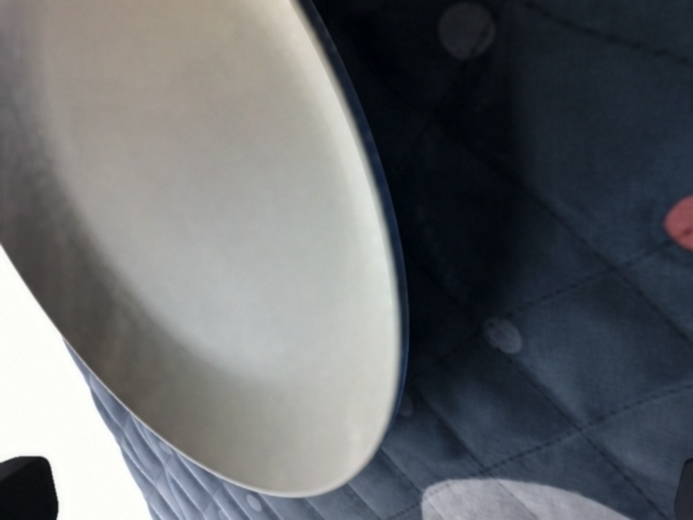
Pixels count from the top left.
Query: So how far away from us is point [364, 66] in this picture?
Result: About 11.3 cm from the camera.
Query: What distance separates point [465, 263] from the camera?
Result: It's about 12.0 cm away.
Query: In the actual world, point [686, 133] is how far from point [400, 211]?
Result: Around 5.7 cm, point to point.
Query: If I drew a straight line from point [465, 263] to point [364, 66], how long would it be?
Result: My estimate is 4.6 cm.
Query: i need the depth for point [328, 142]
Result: It's about 12.1 cm away.
